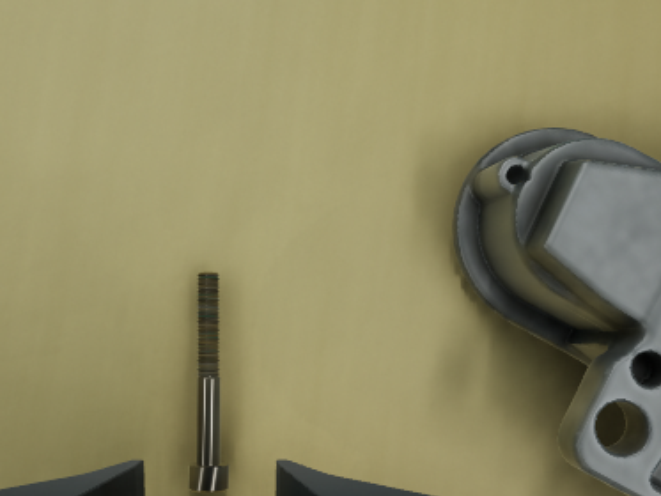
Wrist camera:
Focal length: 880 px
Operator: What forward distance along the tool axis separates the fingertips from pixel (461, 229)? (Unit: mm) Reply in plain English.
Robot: Still 30 millimeters.
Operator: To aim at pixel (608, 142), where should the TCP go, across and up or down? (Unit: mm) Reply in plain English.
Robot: 86 millimeters to the right and 73 millimeters up should do it.
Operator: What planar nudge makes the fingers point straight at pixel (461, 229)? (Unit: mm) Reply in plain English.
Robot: That's 59 millimeters to the right and 50 millimeters up.
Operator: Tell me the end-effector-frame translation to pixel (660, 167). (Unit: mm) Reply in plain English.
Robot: The fingertips will meet pixel (660, 167) after a gripper-frame move of 97 millimeters to the right, 67 millimeters up and 13 millimeters forward.
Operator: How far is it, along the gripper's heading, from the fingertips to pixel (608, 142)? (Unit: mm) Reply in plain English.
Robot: 14 millimeters or so.
